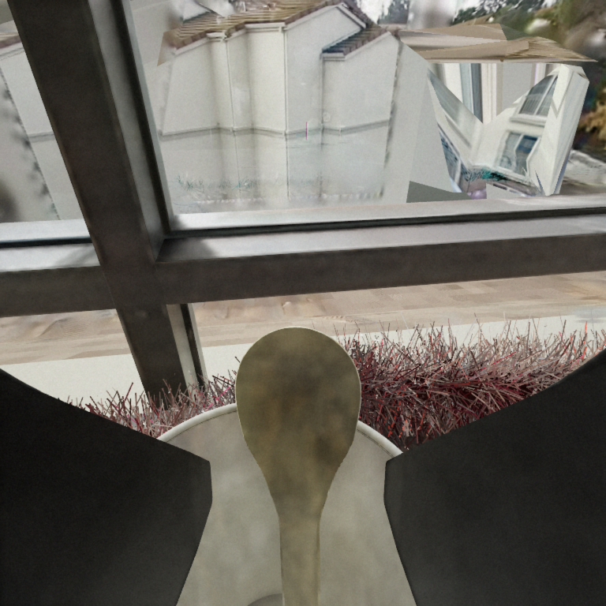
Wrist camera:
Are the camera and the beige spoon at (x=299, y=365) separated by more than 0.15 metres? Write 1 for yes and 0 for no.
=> 0
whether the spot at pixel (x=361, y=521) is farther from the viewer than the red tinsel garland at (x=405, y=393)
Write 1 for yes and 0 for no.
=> 0
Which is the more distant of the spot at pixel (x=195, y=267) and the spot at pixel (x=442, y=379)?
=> the spot at pixel (x=195, y=267)
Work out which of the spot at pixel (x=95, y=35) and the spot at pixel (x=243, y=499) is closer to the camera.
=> The spot at pixel (x=243, y=499) is closer to the camera.
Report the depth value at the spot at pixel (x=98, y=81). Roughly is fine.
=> It's 0.24 metres away.
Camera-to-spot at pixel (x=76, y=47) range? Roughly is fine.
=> It's roughly 0.22 metres from the lens.
